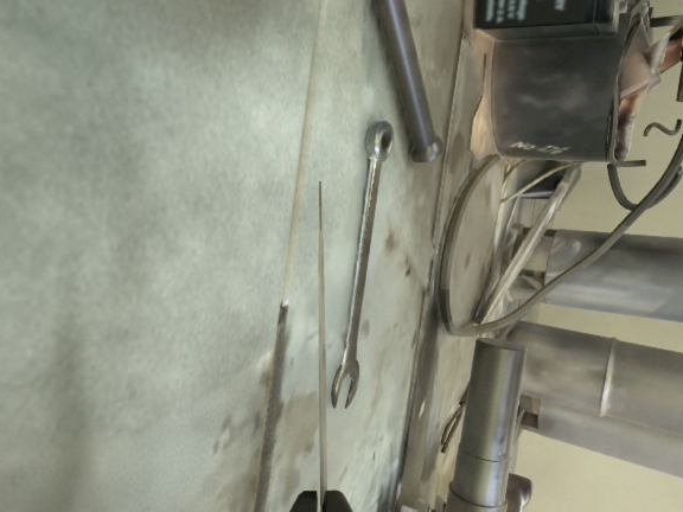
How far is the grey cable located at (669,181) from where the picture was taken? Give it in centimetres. 49.9 cm
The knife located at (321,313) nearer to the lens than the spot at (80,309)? yes
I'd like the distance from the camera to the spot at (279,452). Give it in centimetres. 26.7 cm
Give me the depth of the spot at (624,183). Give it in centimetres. 96.0 cm
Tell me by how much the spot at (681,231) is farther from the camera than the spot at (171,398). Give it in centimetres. 71.7 cm
